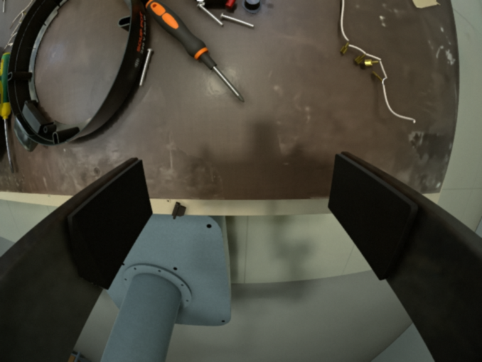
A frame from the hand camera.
<question>In the gripper frame, what is the left/right and up/down move toward the black plastic ring at pixel (24, 95)?</question>
<answer>Relative to where the gripper currently aims, the black plastic ring at pixel (24, 95) lies 307 mm left and 87 mm up.</answer>
<question>Work out how far the gripper fingertips are from the white wire at pixel (343, 51).</question>
<answer>Right now, the white wire at pixel (343, 51) is 199 mm from the gripper tips.</answer>
<question>Are your fingers closer to the surface at (240, 71) or the surface at (443, 96)?</question>
<answer>Considering the surface at (240, 71) and the surface at (443, 96), the one nearest the gripper tips turns out to be the surface at (240, 71).</answer>
<question>lateral delta fingertips to the surface at (446, 124)</question>
<answer>The left/right gap between the gripper fingers and the surface at (446, 124) measures 326 mm right.</answer>
<question>How far does the arm still need to advance before the fingertips are even with the black plastic ring at pixel (24, 95)?</question>
<answer>Moving straight along its axis, the tool tip reaches the level of the black plastic ring at pixel (24, 95) after 120 mm.</answer>
<question>How much further along its pointing direction must the tool tip go to reach the level of the surface at (446, 124)?</question>
<answer>Along where the gripper points, the separation between its tips and the surface at (446, 124) is 130 mm.</answer>
<question>For the gripper to line up with the surface at (446, 124), what vertical move in the gripper's frame is needed?</question>
<answer>To line the gripper up with the surface at (446, 124) in its own frame, it must move 41 mm up.</answer>
